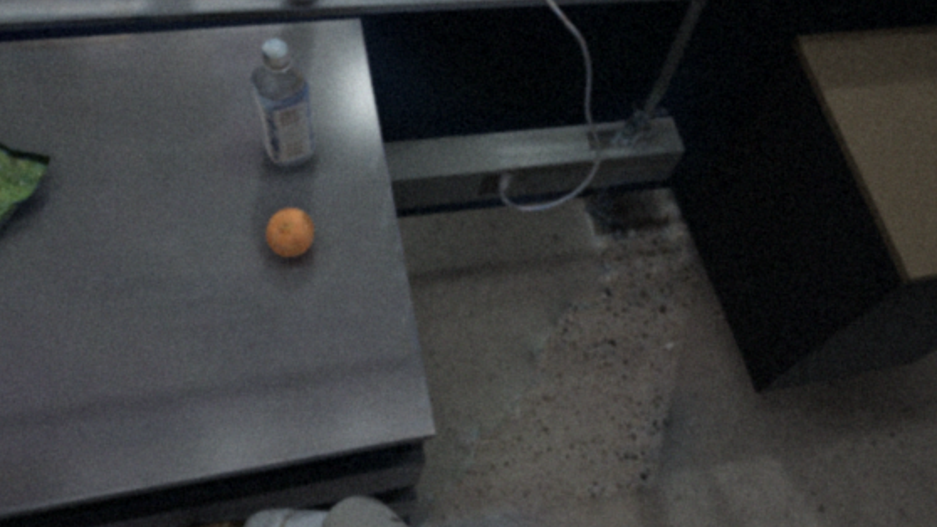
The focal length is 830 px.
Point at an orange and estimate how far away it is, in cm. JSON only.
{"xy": [298, 232], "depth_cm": 99.0}
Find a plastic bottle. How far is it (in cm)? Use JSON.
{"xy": [284, 99], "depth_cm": 96.4}
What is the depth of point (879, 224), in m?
1.392
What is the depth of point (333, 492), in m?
1.117
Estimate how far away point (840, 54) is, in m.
1.546
